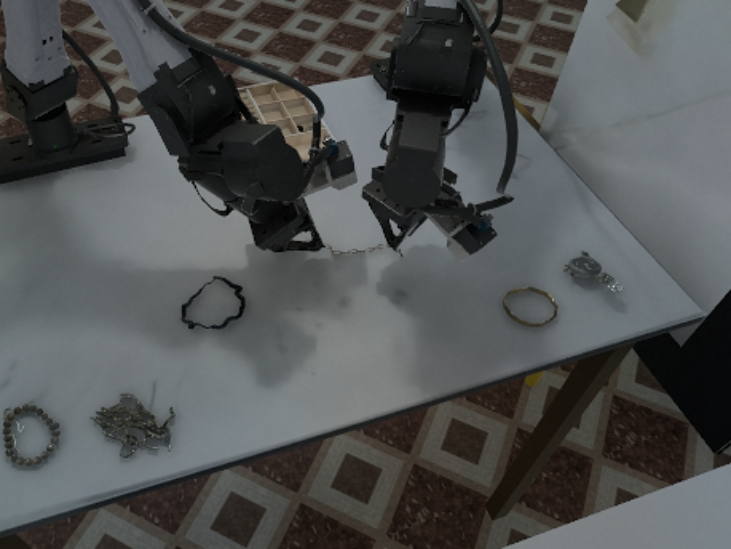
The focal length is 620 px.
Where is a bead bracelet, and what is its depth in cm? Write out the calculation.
Pixel: (11, 415)
Edges: (3, 438), (59, 430)
Apparent span = sqrt((59 - 3)^2 + (438 - 430)^2) = 57 px
Real span: about 5.5 cm
Depth = focal length * real span / apparent span = 620 * 5.5 / 57 = 59.8 cm
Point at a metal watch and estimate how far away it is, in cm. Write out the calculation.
Pixel: (578, 268)
Edges: (571, 260), (623, 286)
Apparent span = sqrt((623 - 571)^2 + (286 - 260)^2) = 58 px
Real span: about 7.0 cm
Depth = focal length * real span / apparent span = 620 * 7.0 / 58 = 74.8 cm
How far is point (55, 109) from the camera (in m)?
0.85
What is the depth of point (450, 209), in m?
0.65
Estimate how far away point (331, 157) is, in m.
0.69
